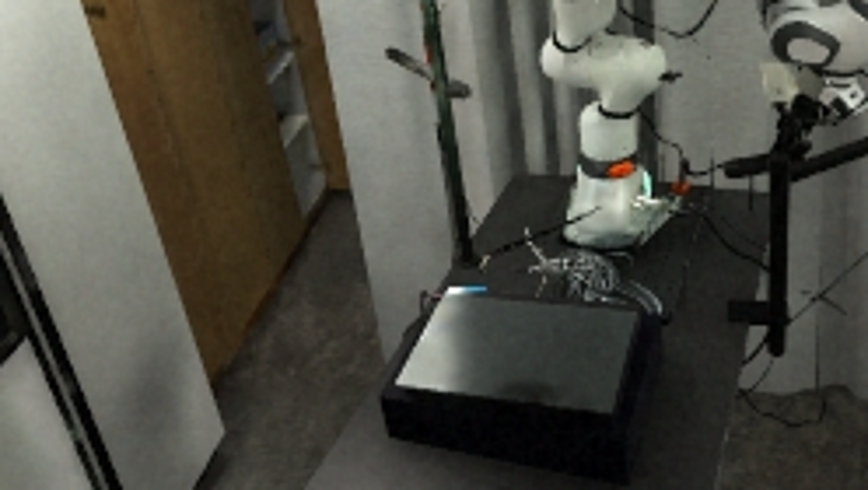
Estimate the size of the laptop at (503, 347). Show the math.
Real size ≈ 34.6 cm
Endpoints: (420, 336), (629, 365)
Size in the image = √((629 - 420)² + (365 - 336)²) = 211 px
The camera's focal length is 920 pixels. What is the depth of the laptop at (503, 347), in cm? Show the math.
Depth = focal length · real size / size in the image = 920 · 34.6 / 211 = 150.9 cm
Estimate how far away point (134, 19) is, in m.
2.704
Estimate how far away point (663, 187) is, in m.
2.092
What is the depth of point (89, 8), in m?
2.503
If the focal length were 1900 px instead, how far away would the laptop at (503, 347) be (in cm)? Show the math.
Depth = focal length · real size / size in the image = 1900 · 34.6 / 211 = 311.6 cm
